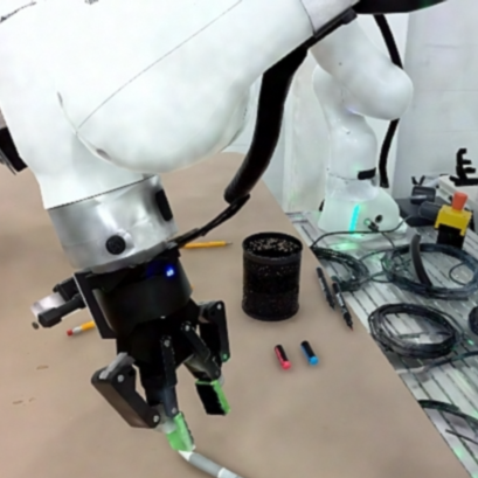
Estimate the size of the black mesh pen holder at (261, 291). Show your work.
Actual size ≈ 12.8 cm
Edges: (272, 231), (272, 321)
Size in the image = 321 - 231 = 90 px
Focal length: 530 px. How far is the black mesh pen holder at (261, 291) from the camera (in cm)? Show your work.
Depth = focal length · actual size / size in the image = 530 · 12.8 / 90 = 75.4 cm
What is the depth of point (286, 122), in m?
2.43
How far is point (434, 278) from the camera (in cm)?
116.9
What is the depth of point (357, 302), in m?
1.07
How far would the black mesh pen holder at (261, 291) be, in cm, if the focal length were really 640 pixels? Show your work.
Depth = focal length · actual size / size in the image = 640 · 12.8 / 90 = 91.0 cm
